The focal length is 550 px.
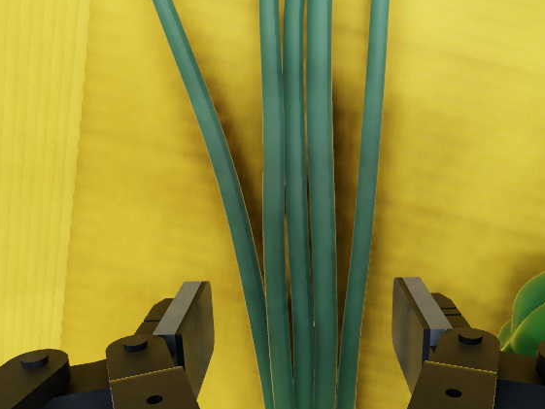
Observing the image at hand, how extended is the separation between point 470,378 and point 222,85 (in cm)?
10.9

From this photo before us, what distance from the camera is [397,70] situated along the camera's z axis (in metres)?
0.16

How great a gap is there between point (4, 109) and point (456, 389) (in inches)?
5.16

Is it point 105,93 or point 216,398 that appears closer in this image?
point 105,93

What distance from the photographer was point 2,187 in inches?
6.18

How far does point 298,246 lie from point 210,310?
0.102 feet

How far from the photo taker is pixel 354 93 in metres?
0.16

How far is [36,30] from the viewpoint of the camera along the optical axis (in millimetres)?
152

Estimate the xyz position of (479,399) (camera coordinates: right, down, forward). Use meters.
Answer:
(0.032, 0.030, 0.080)

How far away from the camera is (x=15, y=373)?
0.344ft

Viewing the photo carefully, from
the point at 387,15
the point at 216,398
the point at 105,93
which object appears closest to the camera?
the point at 387,15

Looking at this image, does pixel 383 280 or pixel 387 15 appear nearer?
pixel 387 15

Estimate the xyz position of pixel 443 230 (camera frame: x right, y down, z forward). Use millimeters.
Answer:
(53, 8, 166)

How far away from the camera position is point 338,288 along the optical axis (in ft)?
0.57

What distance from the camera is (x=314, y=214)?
156mm

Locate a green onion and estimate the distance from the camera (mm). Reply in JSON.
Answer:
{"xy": [279, 387], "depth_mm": 169}

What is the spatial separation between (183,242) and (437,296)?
80 mm

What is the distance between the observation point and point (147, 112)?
0.17m
